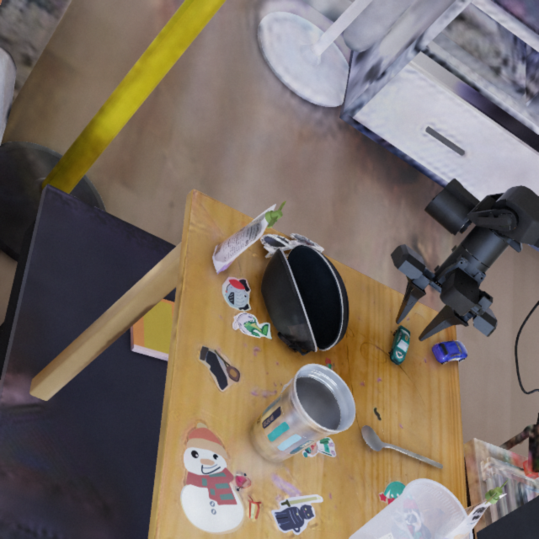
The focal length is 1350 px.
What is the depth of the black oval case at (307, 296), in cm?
193.3
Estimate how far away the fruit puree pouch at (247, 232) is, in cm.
191.9
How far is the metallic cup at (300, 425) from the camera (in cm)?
180.0
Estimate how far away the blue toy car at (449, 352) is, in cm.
216.0
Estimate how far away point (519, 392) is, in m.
3.82
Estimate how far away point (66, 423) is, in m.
2.30
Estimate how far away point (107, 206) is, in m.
3.24
